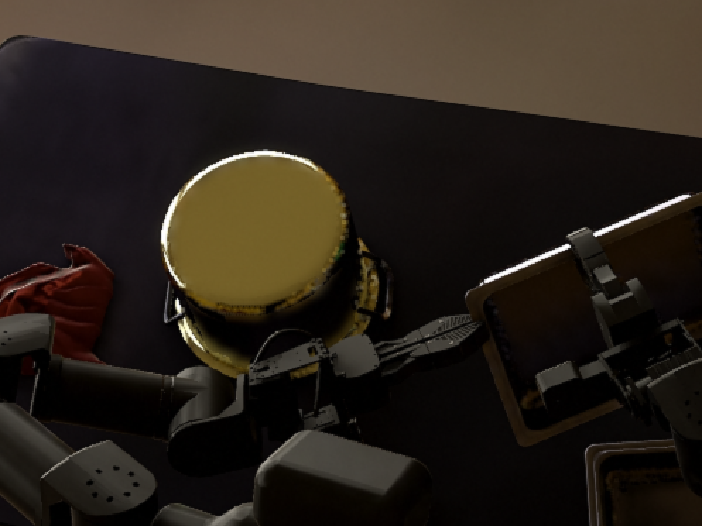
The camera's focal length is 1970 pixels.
**Question:** Camera distance of the large cooking pot seen at (233, 227) in m? No need to be exact. Just the number.
**Answer:** 2.5

**Question:** In this picture, how far from the camera is the surface at (492, 368) in m? No need to be exact. Just the number.
**Answer:** 2.3

**Question:** Between the surface at (627, 295) and the large cooking pot seen at (233, 227), what's the distance in m? No need to be exact. Just the number.
**Answer:** 0.6

**Question:** What's the length of the vector from the surface at (326, 200) to the surface at (492, 368) in m? No need to be exact. Just the number.
**Answer:** 0.3

